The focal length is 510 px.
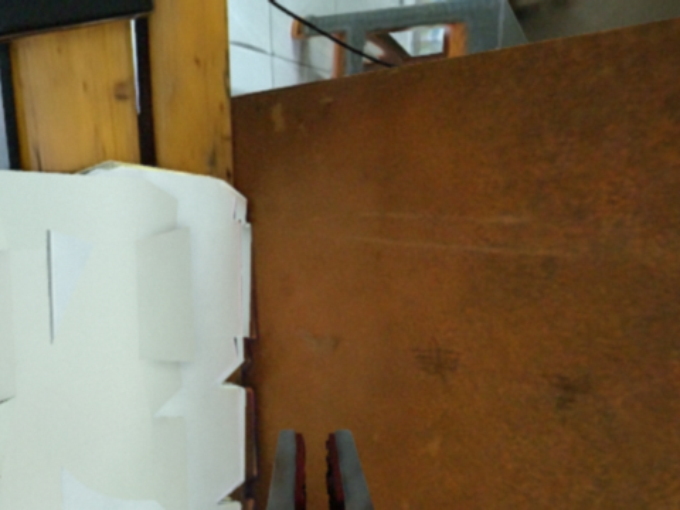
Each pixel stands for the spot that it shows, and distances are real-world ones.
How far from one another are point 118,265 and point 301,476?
264mm

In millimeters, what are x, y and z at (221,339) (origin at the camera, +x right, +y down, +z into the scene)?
(-106, 75, 446)

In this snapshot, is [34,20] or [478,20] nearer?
[34,20]

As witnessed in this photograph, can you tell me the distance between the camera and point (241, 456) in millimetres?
475

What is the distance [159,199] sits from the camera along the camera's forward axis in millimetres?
378

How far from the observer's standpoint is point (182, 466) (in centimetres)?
41.0

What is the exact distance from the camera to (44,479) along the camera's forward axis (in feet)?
1.03

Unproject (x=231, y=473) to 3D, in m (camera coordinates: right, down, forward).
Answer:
(-0.101, 0.203, 0.464)

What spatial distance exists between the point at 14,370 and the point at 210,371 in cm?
16.8

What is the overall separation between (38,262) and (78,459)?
138mm

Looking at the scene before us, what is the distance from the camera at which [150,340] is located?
37.6cm

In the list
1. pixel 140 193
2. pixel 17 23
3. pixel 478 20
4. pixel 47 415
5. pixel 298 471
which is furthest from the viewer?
pixel 478 20

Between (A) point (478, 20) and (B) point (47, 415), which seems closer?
(B) point (47, 415)

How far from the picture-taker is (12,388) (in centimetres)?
29.3

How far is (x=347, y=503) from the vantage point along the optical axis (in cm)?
12.6

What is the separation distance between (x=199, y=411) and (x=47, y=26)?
0.31 metres

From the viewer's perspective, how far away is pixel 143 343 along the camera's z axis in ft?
1.22

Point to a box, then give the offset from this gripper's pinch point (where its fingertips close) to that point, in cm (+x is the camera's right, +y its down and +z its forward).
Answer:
[115, 439], offset (-15.4, 6.7, 18.7)

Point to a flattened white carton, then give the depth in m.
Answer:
[201, 401], 0.428 m
